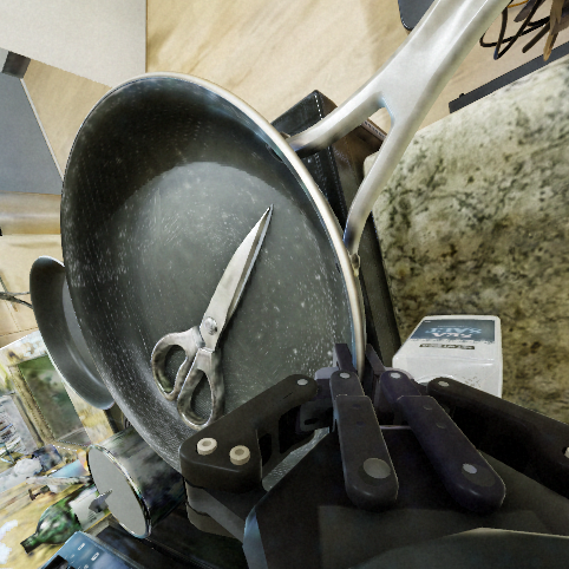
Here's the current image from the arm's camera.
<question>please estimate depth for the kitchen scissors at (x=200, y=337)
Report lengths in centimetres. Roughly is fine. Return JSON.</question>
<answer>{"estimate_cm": 24}</answer>
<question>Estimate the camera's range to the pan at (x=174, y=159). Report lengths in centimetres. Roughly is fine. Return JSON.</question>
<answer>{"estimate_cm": 23}</answer>
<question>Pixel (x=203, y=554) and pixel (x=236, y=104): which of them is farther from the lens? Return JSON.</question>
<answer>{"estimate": "pixel (x=203, y=554)"}</answer>
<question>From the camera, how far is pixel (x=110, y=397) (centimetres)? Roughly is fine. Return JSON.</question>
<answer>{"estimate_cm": 63}</answer>
